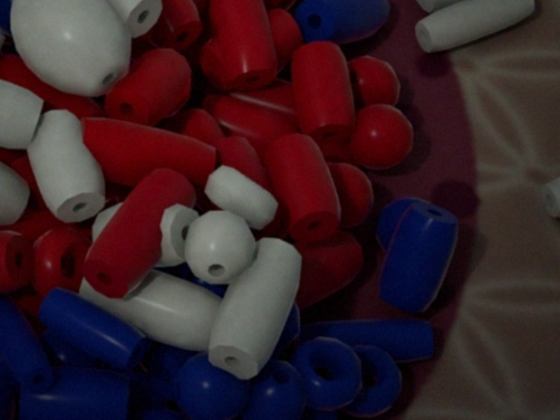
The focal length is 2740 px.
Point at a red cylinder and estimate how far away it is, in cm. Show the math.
Pixel: (310, 191)
Edges: (285, 135), (320, 240)
Span in pixels = √((320 − 285)² + (240 − 135)²) = 111 px
Real span ≈ 2.6 cm
Depth = focal length × real span / span in pixels = 2740 × 2.6 / 111 = 64.2 cm
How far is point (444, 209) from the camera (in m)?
0.651
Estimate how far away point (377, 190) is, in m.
0.683
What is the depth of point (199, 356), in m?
0.608
